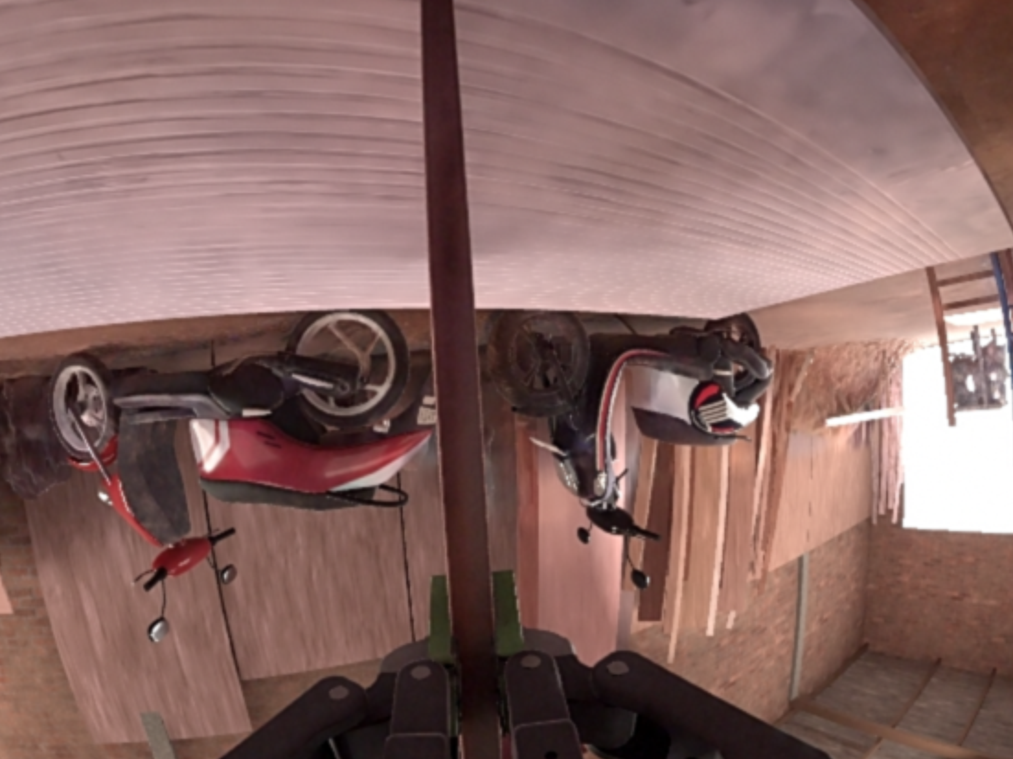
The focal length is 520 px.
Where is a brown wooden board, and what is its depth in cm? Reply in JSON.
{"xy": [438, 61], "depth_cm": 12.6}
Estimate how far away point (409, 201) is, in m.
0.43
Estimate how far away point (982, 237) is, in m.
0.46
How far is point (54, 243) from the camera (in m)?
0.35
